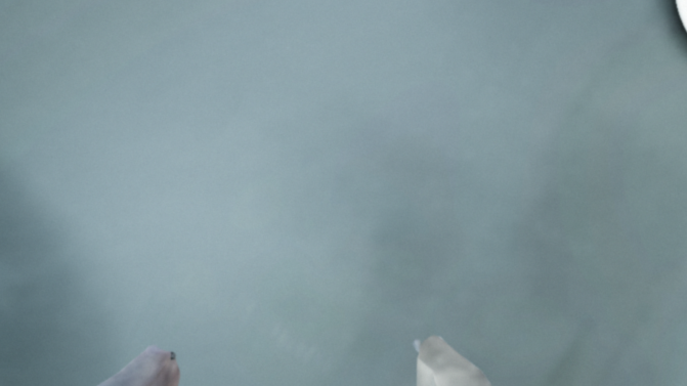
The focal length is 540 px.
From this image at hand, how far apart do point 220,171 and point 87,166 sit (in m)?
0.066

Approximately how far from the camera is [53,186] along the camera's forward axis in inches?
10.73

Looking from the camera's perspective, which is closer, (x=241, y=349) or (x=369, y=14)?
(x=369, y=14)

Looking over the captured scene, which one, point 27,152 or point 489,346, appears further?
point 489,346

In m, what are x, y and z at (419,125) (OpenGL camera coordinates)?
(0.039, 0.035, -0.279)

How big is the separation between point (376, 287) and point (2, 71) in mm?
215

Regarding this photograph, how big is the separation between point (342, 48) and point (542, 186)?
0.415 ft

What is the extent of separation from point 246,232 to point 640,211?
21.0 centimetres

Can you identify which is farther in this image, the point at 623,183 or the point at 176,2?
the point at 623,183

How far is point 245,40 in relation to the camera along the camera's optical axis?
26.8 centimetres

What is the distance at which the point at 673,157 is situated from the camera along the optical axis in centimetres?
28.9

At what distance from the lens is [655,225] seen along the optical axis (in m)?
0.294

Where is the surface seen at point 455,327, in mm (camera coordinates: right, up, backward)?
(61, -73, -295)

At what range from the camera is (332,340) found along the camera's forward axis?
0.959 feet

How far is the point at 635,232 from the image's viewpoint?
0.294 m

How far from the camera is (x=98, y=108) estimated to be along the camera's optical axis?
10.57 inches

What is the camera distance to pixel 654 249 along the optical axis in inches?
11.63

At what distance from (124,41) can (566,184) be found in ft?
0.774

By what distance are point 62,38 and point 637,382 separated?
0.354 metres

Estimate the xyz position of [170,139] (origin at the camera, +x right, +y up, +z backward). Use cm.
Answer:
(-8.7, 2.7, -27.3)

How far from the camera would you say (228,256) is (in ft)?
0.927
